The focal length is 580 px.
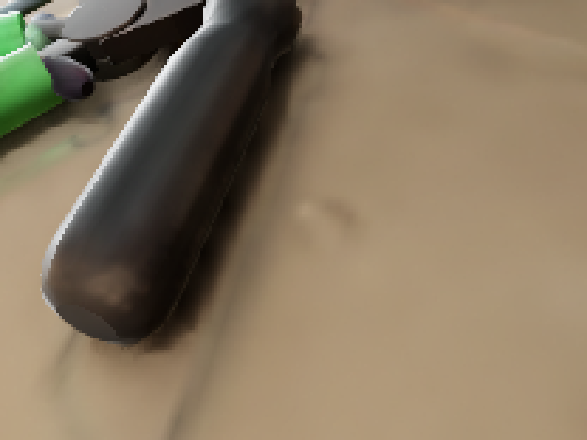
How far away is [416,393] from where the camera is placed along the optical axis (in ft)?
0.264

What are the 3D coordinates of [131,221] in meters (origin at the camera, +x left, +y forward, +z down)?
(0.025, 0.084, 0.000)

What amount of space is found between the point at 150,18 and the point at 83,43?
0.063ft

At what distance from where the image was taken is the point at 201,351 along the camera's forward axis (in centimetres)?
8.9

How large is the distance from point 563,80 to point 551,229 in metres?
0.035

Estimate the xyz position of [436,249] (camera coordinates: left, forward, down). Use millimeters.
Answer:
(-20, 94, 4)

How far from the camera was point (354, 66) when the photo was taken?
0.130 metres

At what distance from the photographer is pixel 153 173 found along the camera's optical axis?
0.090 metres

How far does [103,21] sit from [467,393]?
12.2 centimetres

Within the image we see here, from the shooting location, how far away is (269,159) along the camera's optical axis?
115 mm

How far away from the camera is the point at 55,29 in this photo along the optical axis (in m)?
0.146

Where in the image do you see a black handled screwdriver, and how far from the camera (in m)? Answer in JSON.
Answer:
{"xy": [249, 18], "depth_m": 0.119}

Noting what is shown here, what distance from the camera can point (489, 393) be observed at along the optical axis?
3.11 inches

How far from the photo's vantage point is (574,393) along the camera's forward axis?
0.255ft
